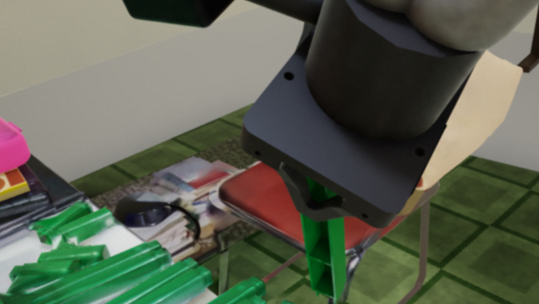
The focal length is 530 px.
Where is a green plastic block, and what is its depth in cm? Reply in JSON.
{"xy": [323, 281], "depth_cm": 37.6}
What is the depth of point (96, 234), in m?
0.63
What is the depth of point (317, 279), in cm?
37.3
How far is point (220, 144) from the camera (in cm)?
182.8
